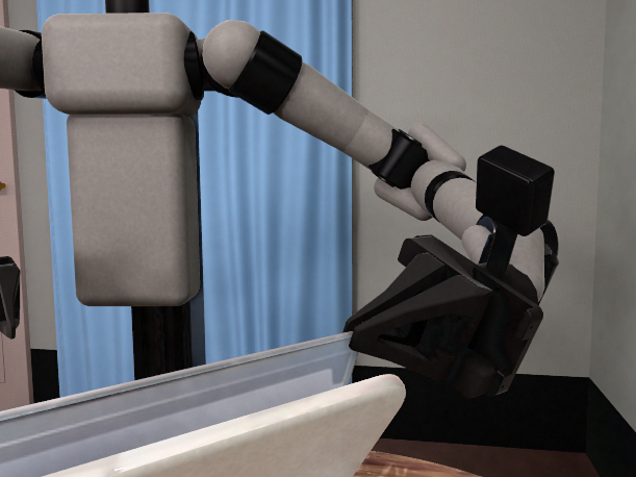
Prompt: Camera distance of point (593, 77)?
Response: 184 centimetres

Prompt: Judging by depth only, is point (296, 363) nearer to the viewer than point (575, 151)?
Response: yep

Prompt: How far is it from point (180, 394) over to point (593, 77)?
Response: 200 centimetres

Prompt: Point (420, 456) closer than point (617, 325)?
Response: nope

